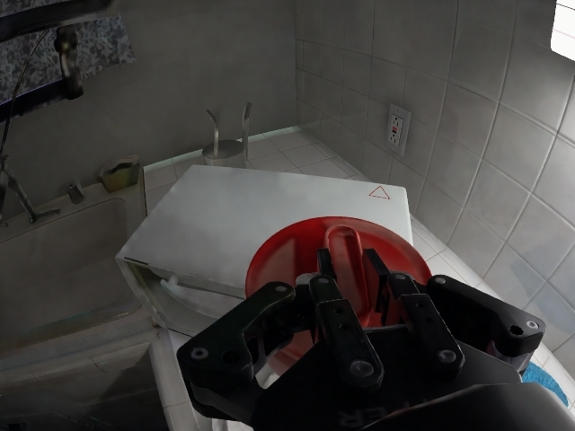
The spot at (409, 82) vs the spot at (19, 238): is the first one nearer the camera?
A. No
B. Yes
B. Yes
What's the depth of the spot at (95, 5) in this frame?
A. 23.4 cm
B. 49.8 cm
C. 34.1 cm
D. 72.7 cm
A. 23.4 cm
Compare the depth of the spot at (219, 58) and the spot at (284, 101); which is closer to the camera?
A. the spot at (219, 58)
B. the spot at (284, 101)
A. the spot at (219, 58)
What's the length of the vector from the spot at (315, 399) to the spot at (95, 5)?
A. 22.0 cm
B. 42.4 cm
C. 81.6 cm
B. 42.4 cm
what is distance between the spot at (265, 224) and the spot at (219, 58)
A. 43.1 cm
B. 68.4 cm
B. 68.4 cm
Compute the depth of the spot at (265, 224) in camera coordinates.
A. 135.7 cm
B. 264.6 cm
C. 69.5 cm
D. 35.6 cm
D. 35.6 cm
